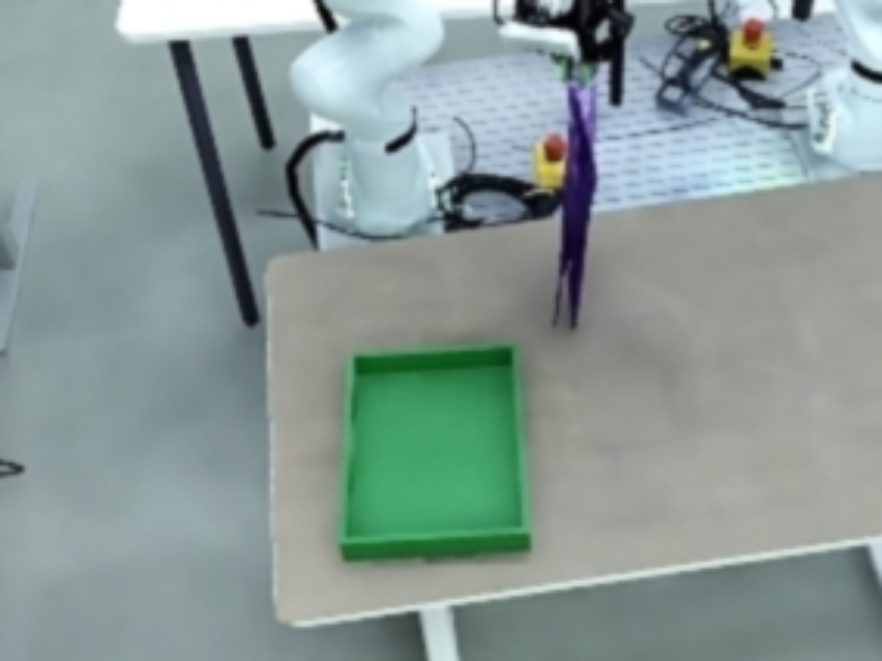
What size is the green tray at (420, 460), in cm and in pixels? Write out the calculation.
True size ~ 23.8 cm
Edge pixels: (341, 457), (524, 446)
Size in pixels = sqrt((524 - 341)**2 + (457 - 446)**2) = 183 px
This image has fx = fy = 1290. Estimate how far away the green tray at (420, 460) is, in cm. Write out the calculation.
Depth = focal length * true size / size in pixels = 1290 * 23.8 / 183 = 167.8 cm
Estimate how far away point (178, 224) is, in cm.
323.3
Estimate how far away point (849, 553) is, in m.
2.503
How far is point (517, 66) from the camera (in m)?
2.454
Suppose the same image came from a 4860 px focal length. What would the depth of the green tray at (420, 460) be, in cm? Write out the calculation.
Depth = focal length * true size / size in pixels = 4860 * 23.8 / 183 = 632.1 cm
